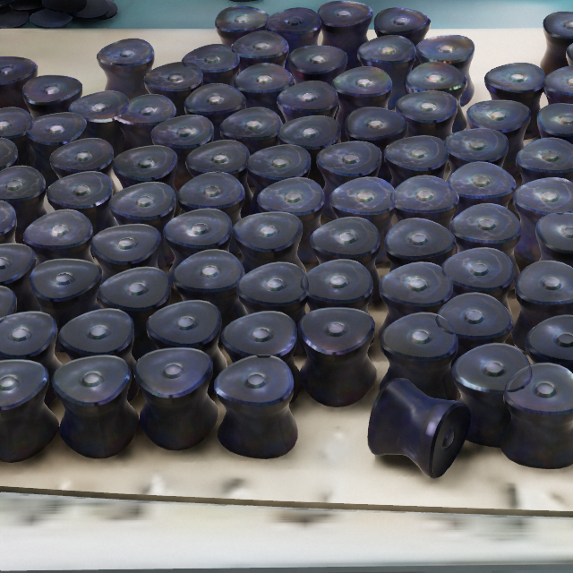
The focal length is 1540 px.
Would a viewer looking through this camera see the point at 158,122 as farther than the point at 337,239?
Yes

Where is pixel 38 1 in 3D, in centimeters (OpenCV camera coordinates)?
(-11.2, -12.9, 69.5)

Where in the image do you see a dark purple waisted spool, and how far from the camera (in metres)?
[416, 436], 0.426 metres

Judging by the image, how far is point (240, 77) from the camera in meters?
0.588

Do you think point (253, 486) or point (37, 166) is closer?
point (253, 486)

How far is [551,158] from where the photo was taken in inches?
20.84

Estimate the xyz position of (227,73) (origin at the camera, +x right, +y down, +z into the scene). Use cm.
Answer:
(-2.3, -8.2, 59.4)

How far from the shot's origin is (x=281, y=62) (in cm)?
60.4

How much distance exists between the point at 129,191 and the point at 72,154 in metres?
0.034

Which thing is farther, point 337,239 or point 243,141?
point 243,141

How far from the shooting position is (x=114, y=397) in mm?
438

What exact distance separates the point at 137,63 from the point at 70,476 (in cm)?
21.3

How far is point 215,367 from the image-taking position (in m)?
0.468

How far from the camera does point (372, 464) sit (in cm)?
44.0

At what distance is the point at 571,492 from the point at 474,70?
0.246 metres

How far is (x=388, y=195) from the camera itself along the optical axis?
516 mm

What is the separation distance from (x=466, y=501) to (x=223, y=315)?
0.344 feet

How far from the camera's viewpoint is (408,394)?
433mm
